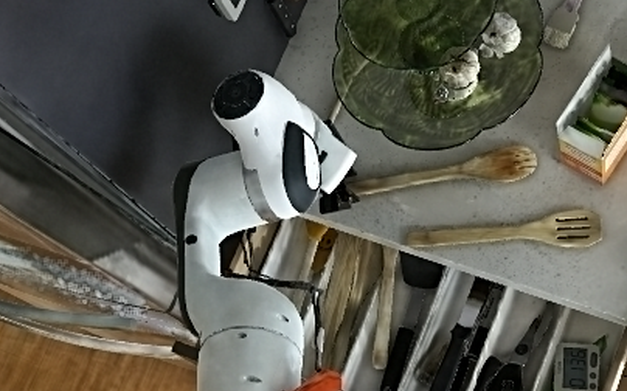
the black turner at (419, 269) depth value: 1.77 m
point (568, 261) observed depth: 1.59 m
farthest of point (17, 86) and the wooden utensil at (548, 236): The wooden utensil at (548, 236)
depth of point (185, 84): 1.56 m
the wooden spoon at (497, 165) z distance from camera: 1.65 m
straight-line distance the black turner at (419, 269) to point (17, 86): 0.75 m
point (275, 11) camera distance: 1.70 m
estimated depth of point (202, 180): 1.38 m
